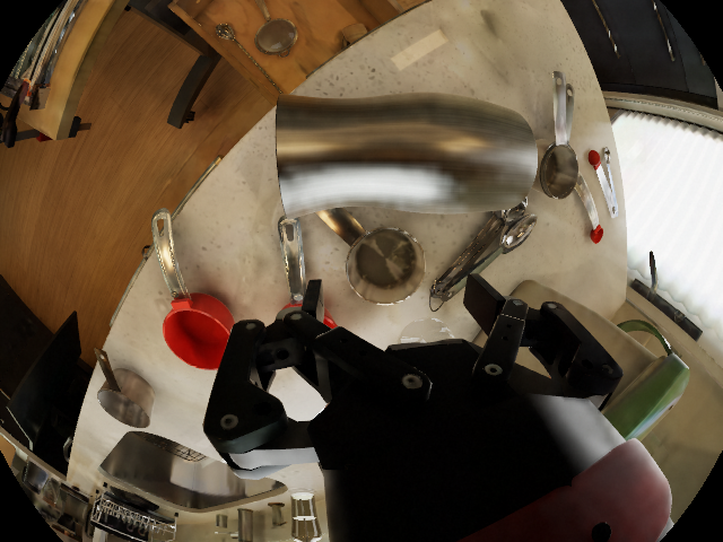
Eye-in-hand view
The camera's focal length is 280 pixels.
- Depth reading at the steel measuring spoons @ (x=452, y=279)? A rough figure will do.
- Measured from the camera, the steel measuring spoons @ (x=452, y=279) is 0.27 metres away.
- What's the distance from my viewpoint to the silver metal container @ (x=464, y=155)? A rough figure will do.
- From where the picture was taken, the silver metal container @ (x=464, y=155) is about 0.13 metres away.
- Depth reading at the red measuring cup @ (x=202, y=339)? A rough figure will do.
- The z-distance from the camera to the red measuring cup @ (x=202, y=339) is 0.25 metres.
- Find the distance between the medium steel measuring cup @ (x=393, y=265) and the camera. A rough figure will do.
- The picture puts the medium steel measuring cup @ (x=393, y=265) at a depth of 0.24 metres.
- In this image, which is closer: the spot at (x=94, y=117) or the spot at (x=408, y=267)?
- Looking at the spot at (x=94, y=117) and the spot at (x=408, y=267), the camera sits closer to the spot at (x=408, y=267).
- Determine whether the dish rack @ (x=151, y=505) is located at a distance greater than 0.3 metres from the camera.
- Yes.
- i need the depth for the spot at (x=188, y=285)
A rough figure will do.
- From the lens, the spot at (x=188, y=285) is about 0.23 metres away.
